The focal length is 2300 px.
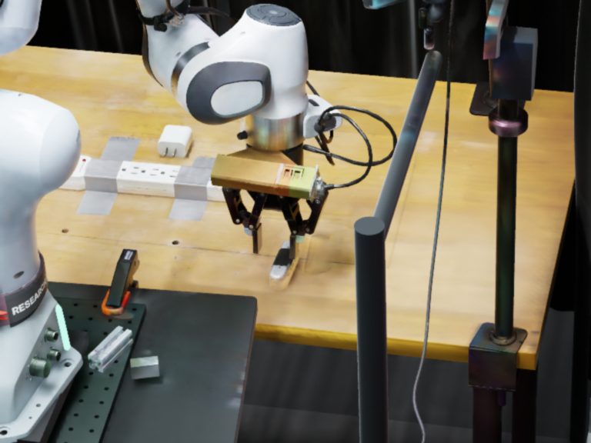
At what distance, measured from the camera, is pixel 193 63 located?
2.854 metres

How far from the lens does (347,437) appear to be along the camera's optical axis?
12.914 feet

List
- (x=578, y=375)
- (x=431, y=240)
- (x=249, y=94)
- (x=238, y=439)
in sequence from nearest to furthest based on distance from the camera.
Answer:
(x=249, y=94) < (x=431, y=240) < (x=578, y=375) < (x=238, y=439)

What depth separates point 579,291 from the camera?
10.886ft

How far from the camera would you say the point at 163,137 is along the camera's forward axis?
130.43 inches

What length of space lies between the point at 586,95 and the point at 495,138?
0.806ft

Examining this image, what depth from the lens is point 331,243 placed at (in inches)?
123.76

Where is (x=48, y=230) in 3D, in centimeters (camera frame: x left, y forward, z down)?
(34.2, 319.4, 1.2)

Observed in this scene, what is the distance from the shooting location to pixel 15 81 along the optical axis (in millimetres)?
3494

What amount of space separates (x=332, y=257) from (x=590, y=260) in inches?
15.13

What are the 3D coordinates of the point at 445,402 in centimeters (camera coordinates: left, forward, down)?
(-26.1, 399.6, 31.4)

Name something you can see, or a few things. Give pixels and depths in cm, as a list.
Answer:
- white power strip [129,177]: 324.0 cm

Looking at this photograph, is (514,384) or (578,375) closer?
(514,384)

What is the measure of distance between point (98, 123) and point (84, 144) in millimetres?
56

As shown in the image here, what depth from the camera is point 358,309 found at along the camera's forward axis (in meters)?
2.441

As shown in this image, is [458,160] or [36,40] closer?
[458,160]

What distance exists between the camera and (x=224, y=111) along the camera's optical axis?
112.61 inches

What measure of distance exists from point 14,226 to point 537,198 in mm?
885
